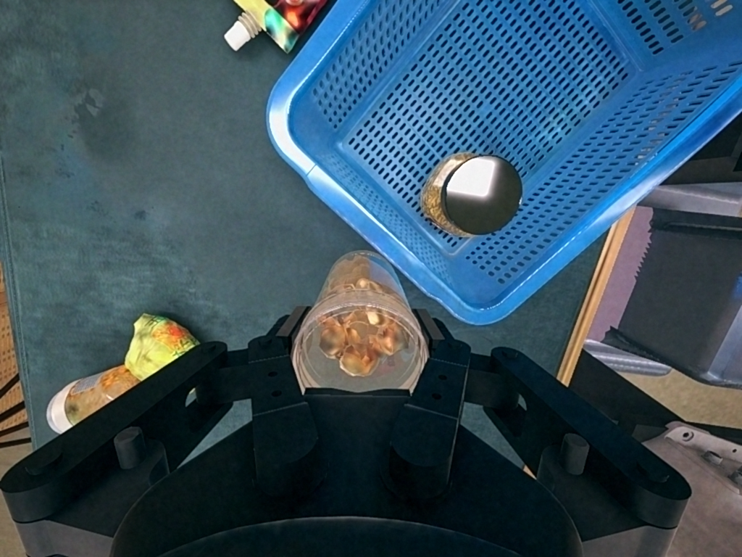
**Moving forward 300 mm along where it's aimed, does the hand stay short of the blue basket at x=722, y=46?
Options: Yes | No**
No

**What lateral and vertical jog brings the TCP onto the line toward the blue basket at x=722, y=46?
Options: right: 303 mm, down: 186 mm | left: 303 mm, down: 186 mm | right: 303 mm, up: 186 mm | left: 303 mm, up: 186 mm**
right: 303 mm, up: 186 mm

